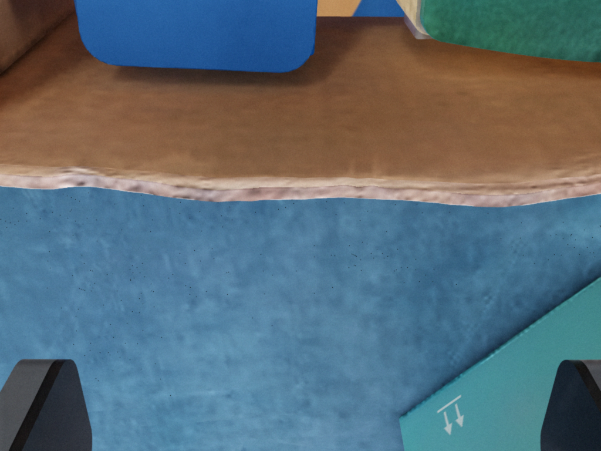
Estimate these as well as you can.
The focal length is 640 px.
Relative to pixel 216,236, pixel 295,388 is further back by 5.8 centimeters.
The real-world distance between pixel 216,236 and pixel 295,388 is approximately 11.8 centimeters.
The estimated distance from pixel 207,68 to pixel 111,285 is 20.7 centimeters.
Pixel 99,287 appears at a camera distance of 35.1 centimeters.
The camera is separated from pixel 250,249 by 34.0 centimeters.
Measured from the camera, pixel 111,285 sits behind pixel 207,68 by 17.6 centimeters.
